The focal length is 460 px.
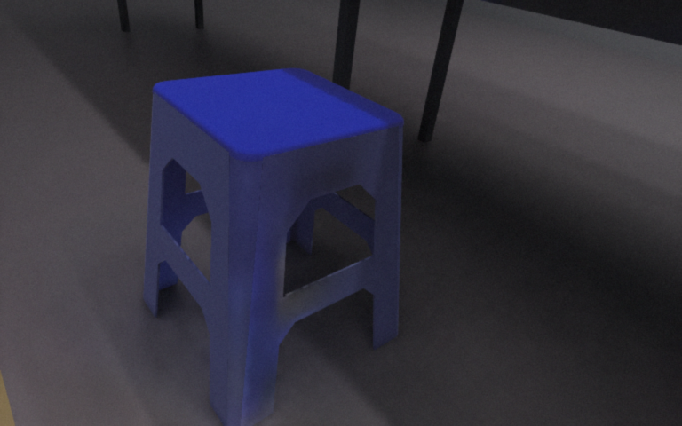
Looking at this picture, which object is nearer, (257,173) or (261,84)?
(257,173)

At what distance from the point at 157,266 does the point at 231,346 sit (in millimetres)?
272

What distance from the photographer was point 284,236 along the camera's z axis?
63.2cm

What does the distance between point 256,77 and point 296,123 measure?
0.691 ft

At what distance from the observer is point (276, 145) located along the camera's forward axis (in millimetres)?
572

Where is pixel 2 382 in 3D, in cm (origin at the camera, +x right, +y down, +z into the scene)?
(-56.5, 28.2, 76.5)

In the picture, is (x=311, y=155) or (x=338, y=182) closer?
(x=311, y=155)

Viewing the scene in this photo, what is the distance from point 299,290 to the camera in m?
0.696

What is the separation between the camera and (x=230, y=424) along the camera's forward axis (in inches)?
28.56

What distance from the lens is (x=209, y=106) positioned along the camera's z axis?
65.6 cm

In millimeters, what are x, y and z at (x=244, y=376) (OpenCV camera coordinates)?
(-145, 247, 691)

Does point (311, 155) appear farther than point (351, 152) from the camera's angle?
No

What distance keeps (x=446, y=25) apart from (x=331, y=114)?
1140mm

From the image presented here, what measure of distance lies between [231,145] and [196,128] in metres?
0.085

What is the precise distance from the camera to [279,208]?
606 millimetres

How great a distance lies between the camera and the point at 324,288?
2.406 ft

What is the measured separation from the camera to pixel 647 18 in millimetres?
768
